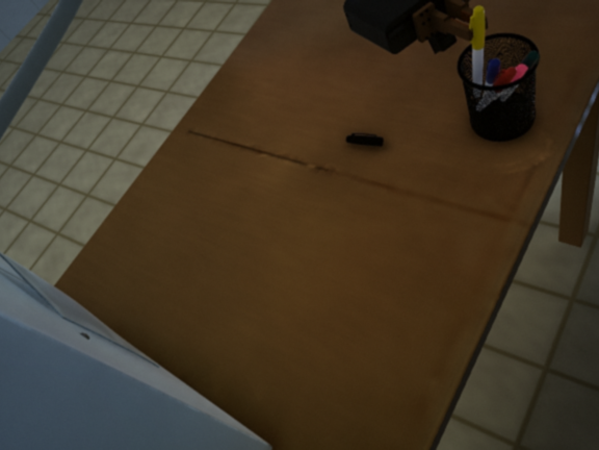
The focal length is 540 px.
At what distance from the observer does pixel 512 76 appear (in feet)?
1.942

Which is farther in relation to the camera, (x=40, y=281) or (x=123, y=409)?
(x=40, y=281)

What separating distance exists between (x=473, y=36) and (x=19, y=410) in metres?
0.550

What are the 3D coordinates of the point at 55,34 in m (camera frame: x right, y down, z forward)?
(-0.102, -0.079, 0.228)

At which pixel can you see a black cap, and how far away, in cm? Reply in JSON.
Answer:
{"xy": [366, 139], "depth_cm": 76.0}

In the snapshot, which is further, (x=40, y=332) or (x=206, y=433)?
(x=206, y=433)

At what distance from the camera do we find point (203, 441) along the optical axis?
0.455 meters

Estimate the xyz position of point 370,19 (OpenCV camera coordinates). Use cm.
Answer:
(8.4, -24.3, 64.1)

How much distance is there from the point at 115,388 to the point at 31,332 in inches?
3.26

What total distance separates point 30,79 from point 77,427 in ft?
0.723

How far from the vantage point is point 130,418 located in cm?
37.5

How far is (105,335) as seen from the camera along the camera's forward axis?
509 mm

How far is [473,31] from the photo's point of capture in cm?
58.9

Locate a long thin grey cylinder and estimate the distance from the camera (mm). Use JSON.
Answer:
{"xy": [26, 78], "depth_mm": 224}

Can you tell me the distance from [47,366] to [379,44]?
521mm

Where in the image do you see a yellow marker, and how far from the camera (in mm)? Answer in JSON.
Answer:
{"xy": [478, 78], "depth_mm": 651}

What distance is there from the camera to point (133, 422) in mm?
379

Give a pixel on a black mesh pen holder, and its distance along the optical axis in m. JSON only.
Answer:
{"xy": [488, 126], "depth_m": 0.712}

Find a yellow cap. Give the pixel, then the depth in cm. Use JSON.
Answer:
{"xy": [477, 36], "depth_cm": 59.2}

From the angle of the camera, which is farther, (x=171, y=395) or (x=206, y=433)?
(x=206, y=433)

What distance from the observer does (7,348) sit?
0.283 metres

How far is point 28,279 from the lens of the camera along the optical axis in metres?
0.487
